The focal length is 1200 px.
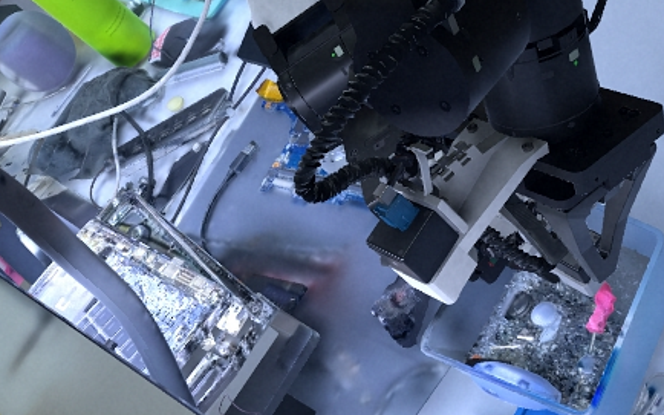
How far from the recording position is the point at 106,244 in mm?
1055

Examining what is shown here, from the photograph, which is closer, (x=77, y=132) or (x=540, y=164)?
(x=540, y=164)

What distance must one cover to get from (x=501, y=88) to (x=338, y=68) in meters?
0.186

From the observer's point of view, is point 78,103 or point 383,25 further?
point 78,103

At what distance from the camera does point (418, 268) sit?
564 millimetres

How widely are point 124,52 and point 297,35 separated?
0.705 m

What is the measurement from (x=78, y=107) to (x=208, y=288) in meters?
0.571

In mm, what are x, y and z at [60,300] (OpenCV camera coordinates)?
(-236, 81, 1044)

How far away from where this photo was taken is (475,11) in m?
0.499

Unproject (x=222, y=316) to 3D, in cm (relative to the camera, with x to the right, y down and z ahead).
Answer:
(-8.3, 8.3, 91.7)

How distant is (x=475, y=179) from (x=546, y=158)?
3.6 cm

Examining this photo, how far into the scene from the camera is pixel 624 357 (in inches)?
31.69

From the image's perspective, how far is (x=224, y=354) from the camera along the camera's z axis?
0.897 metres

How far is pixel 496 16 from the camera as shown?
0.505 m

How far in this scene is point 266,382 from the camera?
3.167 ft

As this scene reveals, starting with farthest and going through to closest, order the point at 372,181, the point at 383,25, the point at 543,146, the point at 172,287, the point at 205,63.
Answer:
1. the point at 205,63
2. the point at 172,287
3. the point at 372,181
4. the point at 543,146
5. the point at 383,25

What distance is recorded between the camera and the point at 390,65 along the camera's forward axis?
1.505 feet
